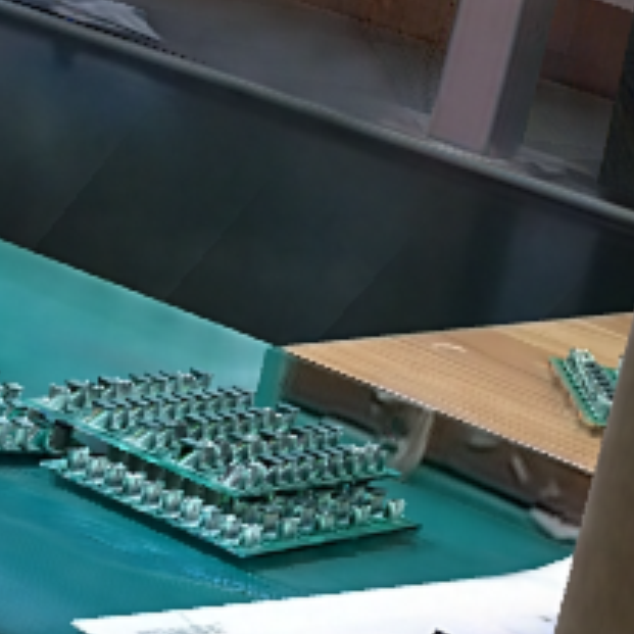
- From this vantage point, how far off is the spot at pixel (439, 353)? Measure in centimetres. A rough figure will do. Leave out the unit.
= 116
- From this vantage point, how far off is the green circuit board at (215, 427)? Measure in centimetres. A rough figure will do. Leave out the unit.
= 102
- From this vantage point, how far off is the spot at pixel (194, 464)? Measure in centimetres. A rough figure will do. Leave out the unit.
= 98
- From this vantage point, how far off is the spot at pixel (22, 467)? Measure in centimetres. A rough figure will do. Leave out the unit.
= 100
